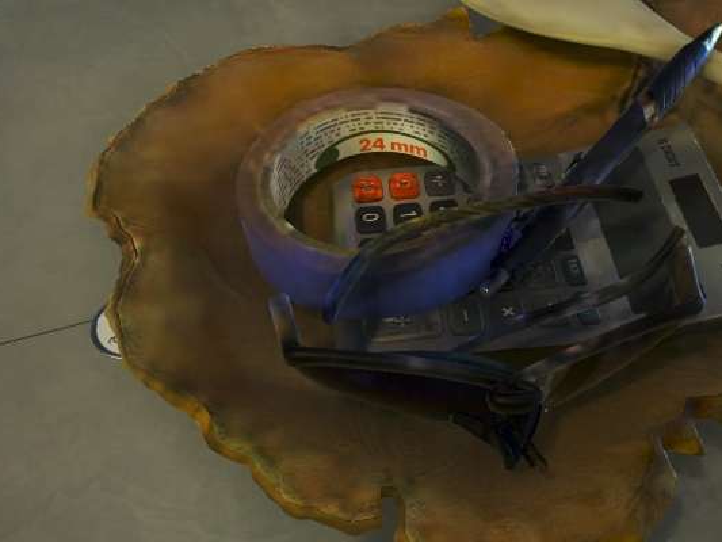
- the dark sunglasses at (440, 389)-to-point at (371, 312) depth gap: 42 millimetres
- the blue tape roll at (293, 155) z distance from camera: 348 millimetres
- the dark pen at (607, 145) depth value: 332 millimetres
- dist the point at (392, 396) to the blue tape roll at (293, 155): 114 millimetres
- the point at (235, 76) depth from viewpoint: 377 millimetres
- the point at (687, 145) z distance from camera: 358 millimetres
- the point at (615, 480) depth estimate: 259 millimetres
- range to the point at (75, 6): 478 millimetres
